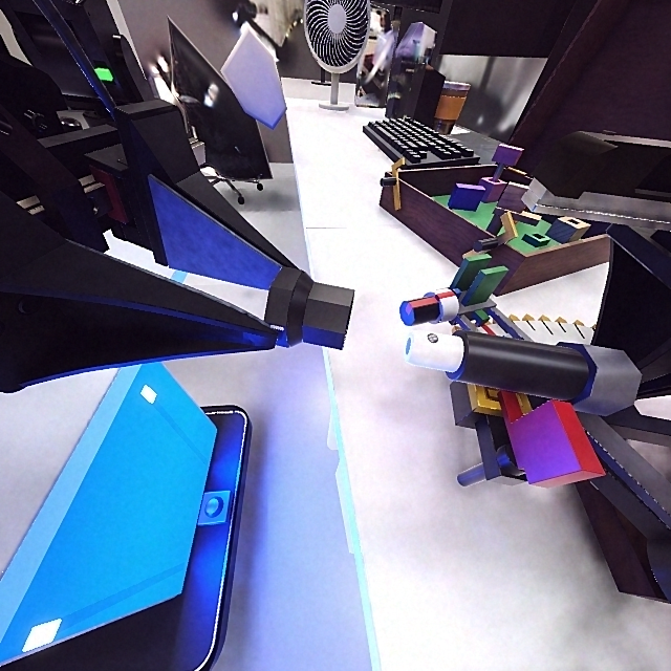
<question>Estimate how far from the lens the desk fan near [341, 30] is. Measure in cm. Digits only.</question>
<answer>76.0</answer>
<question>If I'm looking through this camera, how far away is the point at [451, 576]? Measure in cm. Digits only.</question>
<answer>9.8</answer>
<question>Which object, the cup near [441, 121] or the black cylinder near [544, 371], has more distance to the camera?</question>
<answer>cup</answer>
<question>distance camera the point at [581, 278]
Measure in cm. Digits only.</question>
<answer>25.3</answer>
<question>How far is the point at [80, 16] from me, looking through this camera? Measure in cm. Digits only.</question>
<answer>19.6</answer>
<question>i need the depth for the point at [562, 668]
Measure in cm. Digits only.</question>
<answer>8.5</answer>
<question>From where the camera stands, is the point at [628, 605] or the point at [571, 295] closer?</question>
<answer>point at [628, 605]</answer>
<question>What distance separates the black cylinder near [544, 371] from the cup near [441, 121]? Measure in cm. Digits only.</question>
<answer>93.0</answer>
